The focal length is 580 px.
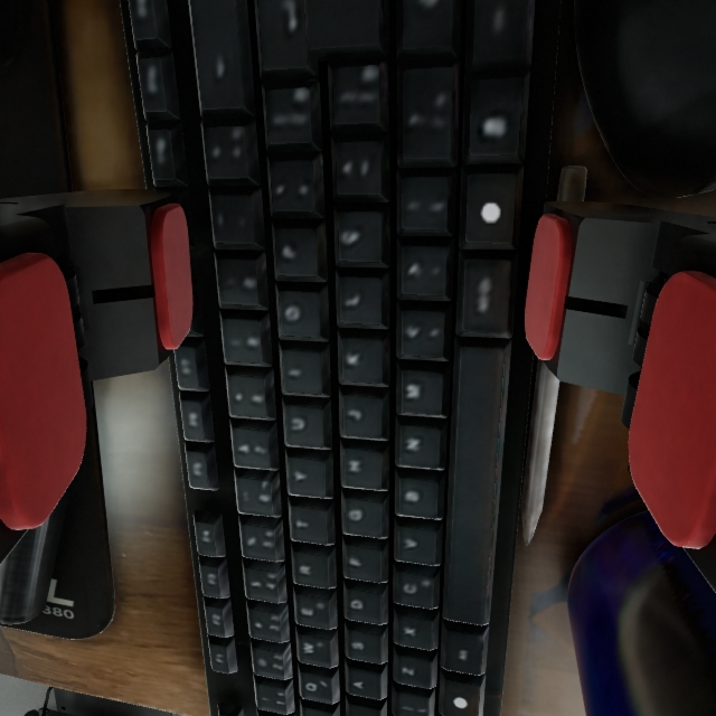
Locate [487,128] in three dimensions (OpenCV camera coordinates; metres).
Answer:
(0.034, -0.061, 0.154)

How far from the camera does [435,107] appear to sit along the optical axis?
0.155 metres

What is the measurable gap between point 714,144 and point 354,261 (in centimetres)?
10.3

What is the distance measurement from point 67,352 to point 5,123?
0.151 meters

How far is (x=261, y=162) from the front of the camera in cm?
17.7

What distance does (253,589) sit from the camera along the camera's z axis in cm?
21.9

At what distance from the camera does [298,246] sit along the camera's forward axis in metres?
0.173

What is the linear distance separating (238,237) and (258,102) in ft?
0.131

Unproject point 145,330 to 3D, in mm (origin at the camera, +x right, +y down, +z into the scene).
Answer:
(-49, -6, 133)

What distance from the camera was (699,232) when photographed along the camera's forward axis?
3.70 inches

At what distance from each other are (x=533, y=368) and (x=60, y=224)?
145 millimetres

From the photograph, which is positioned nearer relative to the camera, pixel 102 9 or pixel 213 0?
pixel 213 0

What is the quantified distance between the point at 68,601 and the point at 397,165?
23.9 centimetres

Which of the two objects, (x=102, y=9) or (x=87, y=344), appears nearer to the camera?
(x=87, y=344)

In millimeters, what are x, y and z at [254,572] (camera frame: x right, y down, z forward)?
(-39, 80, 216)

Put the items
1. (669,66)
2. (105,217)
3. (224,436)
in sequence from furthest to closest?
(224,436) > (669,66) > (105,217)

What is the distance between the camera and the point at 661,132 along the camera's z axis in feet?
0.506

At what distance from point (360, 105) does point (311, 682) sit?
210 millimetres

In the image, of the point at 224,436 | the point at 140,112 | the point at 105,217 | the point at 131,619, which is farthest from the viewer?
the point at 131,619

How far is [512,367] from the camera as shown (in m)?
0.186

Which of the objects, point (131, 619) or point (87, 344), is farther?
point (131, 619)

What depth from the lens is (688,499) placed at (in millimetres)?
72

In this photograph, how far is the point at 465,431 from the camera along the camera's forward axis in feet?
0.601
